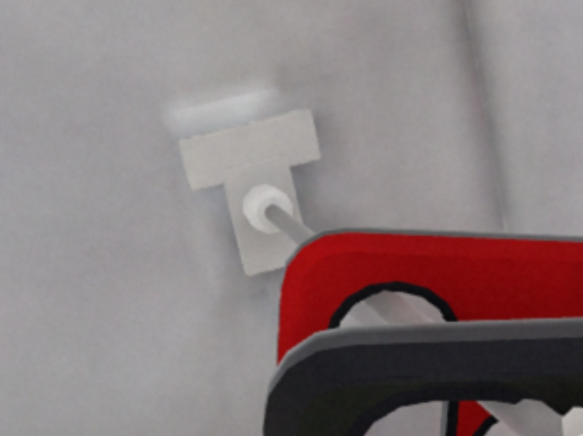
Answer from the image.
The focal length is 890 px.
### Judge whether point (201, 317) lies more than 0.4 m away from the camera. Write 1 for yes and 0 for no.
0

### how far between point (330, 222) and point (569, 141)
Approximately 0.068 m.

### Checking: how far is point (201, 317) from point (413, 123)?
Approximately 0.078 m.

### Camera distance of point (569, 141)?
Approximately 0.211 m.

